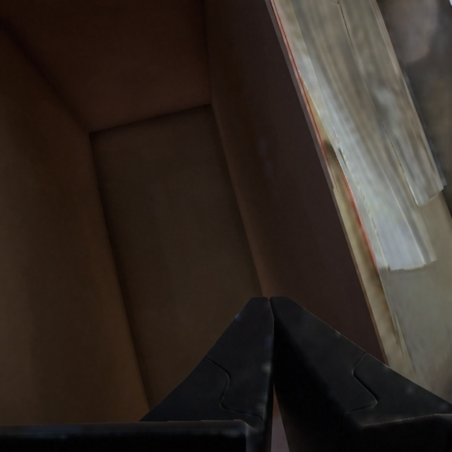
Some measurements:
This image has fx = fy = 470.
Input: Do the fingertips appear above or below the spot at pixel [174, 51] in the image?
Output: Below
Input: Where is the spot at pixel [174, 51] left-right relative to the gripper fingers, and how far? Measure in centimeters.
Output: Left: 4.1 centimeters
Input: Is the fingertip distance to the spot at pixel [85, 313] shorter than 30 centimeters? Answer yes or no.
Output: Yes
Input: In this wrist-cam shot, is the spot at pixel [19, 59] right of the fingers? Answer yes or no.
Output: No
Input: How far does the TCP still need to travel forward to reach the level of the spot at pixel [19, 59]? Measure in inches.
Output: 5.7 inches
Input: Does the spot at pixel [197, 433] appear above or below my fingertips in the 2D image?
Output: Below
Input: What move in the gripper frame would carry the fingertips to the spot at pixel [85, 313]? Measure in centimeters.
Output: Left: 7.6 centimeters / down: 5.4 centimeters / forward: 9.7 centimeters
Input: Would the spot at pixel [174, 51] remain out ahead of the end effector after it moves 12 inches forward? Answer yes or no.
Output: No
